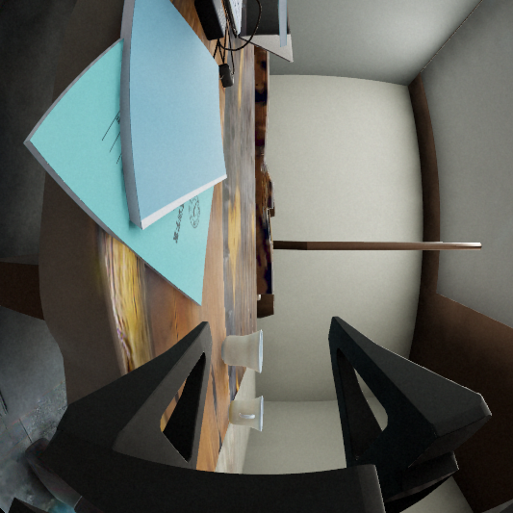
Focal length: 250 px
in-hand camera vertical offset from the tool axis to the teal booklet at <65, 147> = up by 8.7cm
gripper-frame in-plane TCP move to the black laptop charger brick = left by 7.4cm; up by 28.8cm
approach-axis distance from the gripper tips to the black laptop charger brick = 27.7cm
